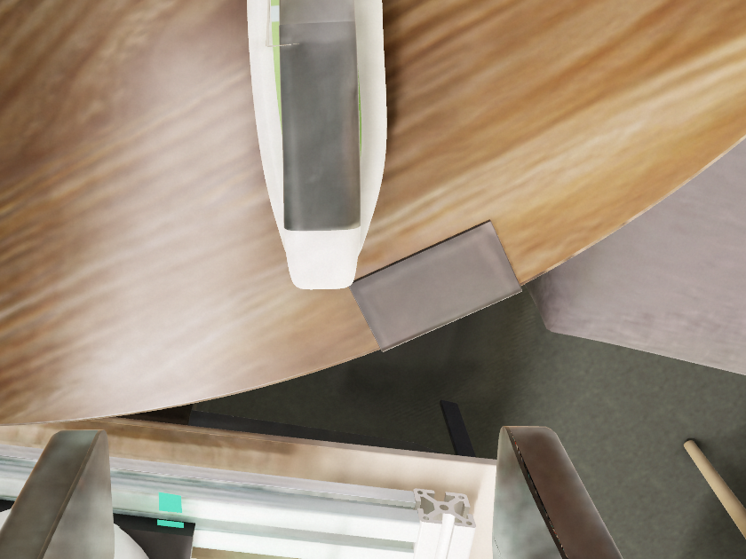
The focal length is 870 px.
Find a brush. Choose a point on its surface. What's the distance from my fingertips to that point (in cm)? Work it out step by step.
Where the fingertips would meet: pixel (302, 476), depth ≈ 11.9 cm
Brush: pixel (337, 26), depth ≈ 20.0 cm
Forward = object depth − fingertip depth = 20.0 − 11.9 = 8.1 cm
Right of the fingertips ≈ 0.7 cm
Down from the fingertips ≈ -7.9 cm
Distance = √(forward² + right² + down²) = √(8.1² + 0.7² + (-7.9)²) = 11.3 cm
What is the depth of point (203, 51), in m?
0.267
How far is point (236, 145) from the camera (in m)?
0.275
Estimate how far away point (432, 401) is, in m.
1.442
